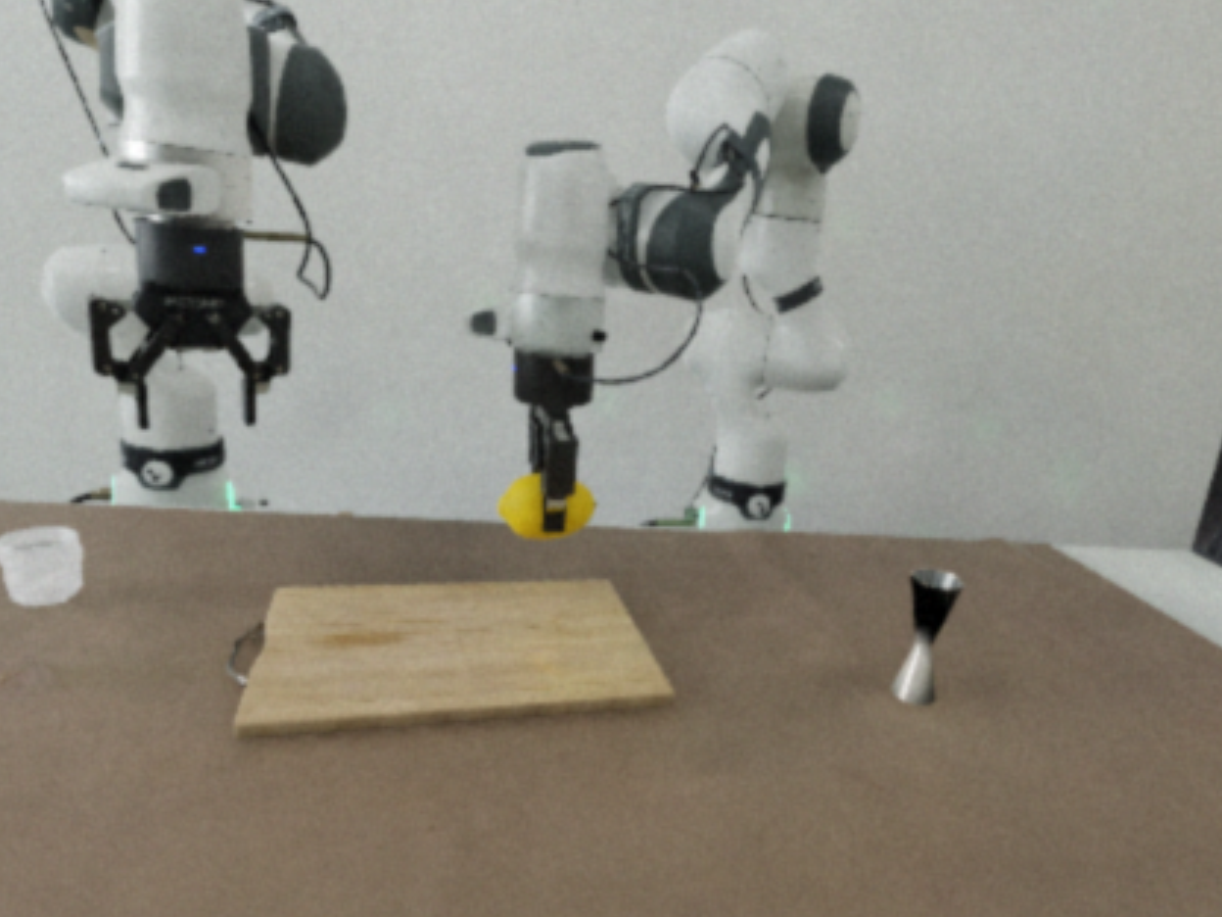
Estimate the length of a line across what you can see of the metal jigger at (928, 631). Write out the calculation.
Actual span ≈ 12.2 cm
Edges: (917, 704), (938, 570)
Span in the image = √((938 − 917)² + (704 − 570)²) = 136 px
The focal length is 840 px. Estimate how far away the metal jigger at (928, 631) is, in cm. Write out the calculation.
Depth = focal length × actual span / span in the image = 840 × 12.2 / 136 = 75.4 cm
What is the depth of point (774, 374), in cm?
122.7
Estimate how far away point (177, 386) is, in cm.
108.1
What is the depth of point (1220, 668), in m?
0.910
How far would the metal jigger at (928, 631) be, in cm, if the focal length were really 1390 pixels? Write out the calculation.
Depth = focal length × actual span / span in the image = 1390 × 12.2 / 136 = 124.7 cm
